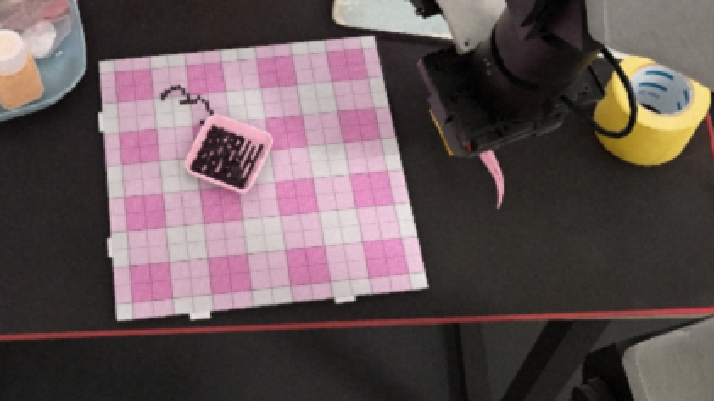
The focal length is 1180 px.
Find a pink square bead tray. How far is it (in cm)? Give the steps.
Location: (258, 136)
Endpoints: (196, 138), (260, 167)
Size in the image = √((260 - 196)² + (167 - 138)²) = 70 px
Physical size ≈ 5.1 cm
Distance from the camera = focal length × physical size / size in the image = 1180 × 5.1 / 70 = 86.0 cm
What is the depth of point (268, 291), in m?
0.80
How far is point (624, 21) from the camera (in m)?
0.53
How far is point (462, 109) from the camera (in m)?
0.73
